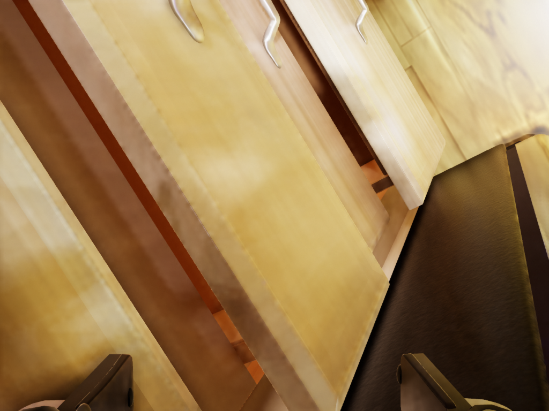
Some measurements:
The horizontal and vertical correction to target the point at <24, 22> is 12cm left and 14cm up.
The displacement from the fingertips to the point at <276, 410> in the end-effector frame is 0cm right, 5cm down and 7cm forward.
The left/right gap between the gripper fingers and the point at <224, 192> measures 2cm left.
The distance between the camera and the point at <24, 22> comes out to 21cm.
